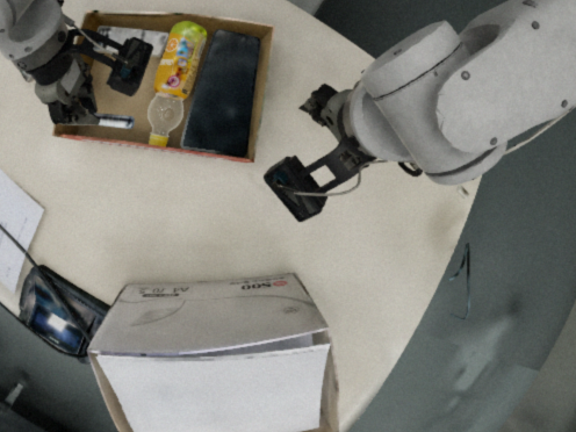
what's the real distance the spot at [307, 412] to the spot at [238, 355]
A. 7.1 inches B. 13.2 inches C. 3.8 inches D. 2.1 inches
A.
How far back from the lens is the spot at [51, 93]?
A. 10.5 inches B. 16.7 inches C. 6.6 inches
A.
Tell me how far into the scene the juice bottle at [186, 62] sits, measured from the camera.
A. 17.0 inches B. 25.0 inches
A.
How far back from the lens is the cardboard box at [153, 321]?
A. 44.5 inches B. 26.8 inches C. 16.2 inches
C.
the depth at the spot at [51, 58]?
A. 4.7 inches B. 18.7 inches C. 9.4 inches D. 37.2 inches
C.
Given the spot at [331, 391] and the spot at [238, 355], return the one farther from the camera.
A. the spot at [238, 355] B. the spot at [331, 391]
B.
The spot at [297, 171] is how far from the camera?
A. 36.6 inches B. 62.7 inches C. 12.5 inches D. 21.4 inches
C.
